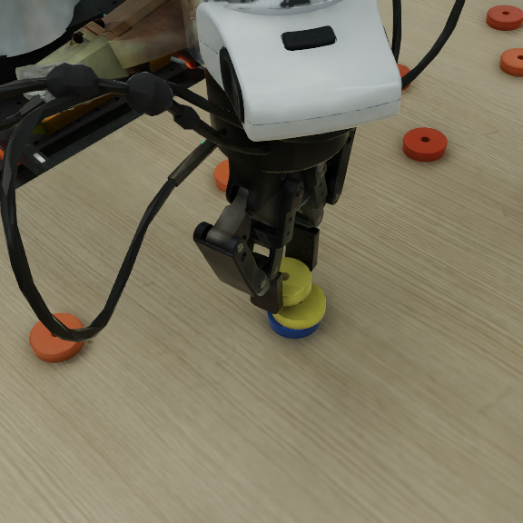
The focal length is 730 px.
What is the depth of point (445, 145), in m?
0.607
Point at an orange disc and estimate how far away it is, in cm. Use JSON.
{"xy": [419, 147], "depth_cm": 60.7}
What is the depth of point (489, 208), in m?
0.565
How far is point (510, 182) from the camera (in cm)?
58.5
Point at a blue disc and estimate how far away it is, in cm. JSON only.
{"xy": [296, 333], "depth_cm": 48.6}
